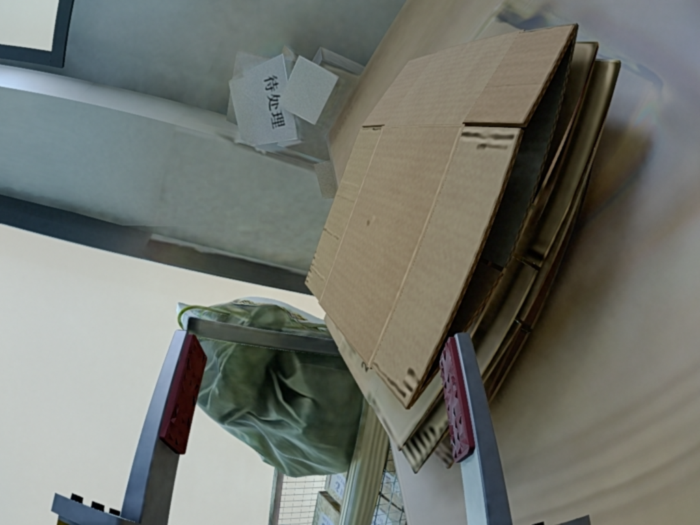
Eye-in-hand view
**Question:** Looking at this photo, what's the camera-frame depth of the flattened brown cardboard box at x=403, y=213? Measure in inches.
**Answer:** It's roughly 9.0 inches from the lens.

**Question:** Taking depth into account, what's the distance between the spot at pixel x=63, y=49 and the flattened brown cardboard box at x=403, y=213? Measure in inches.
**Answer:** Looks like 35.5 inches.

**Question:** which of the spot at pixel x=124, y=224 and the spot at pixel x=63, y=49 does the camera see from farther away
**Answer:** The spot at pixel x=124, y=224 is further.

